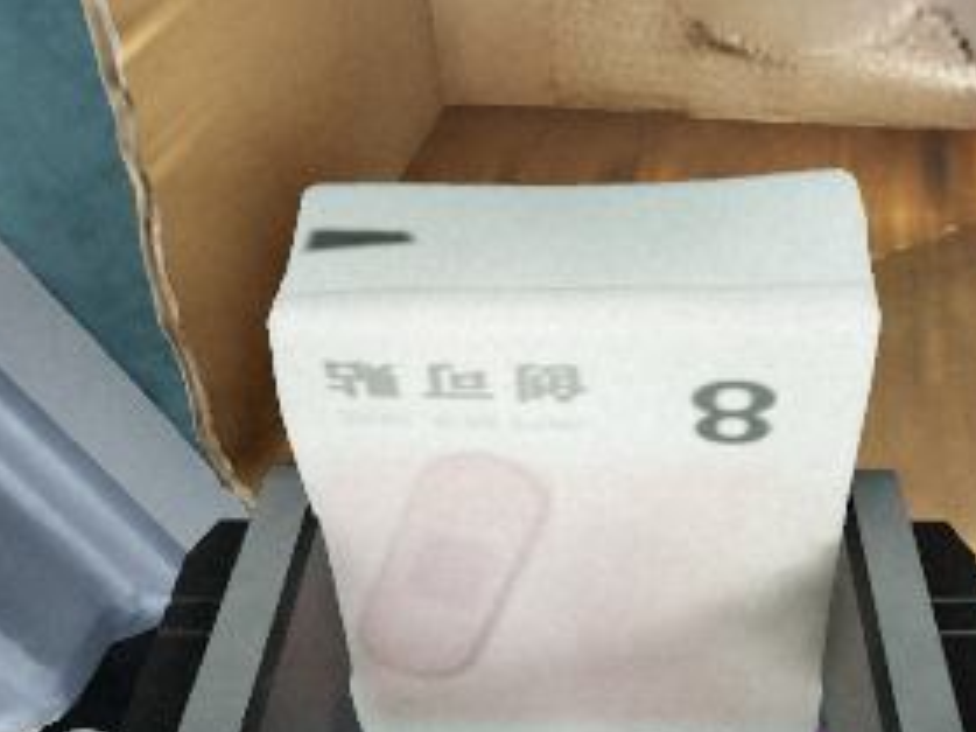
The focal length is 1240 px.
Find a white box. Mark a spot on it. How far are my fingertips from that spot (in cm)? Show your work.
Where the fingertips would meet: pixel (584, 553), depth ≈ 13.2 cm
White box: pixel (533, 579), depth ≈ 12.4 cm
Ahead = object depth − fingertip depth = 12.4 − 13.2 = -0.8 cm
Right of the fingertips ≈ -0.5 cm
Down from the fingertips ≈ 0.2 cm
Total distance = √(ahead² + right² + down²) = √((-0.8)² + (-0.5)² + 0.2²) = 1.0 cm
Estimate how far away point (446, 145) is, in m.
0.313
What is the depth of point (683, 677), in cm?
13.4
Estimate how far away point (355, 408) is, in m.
0.109
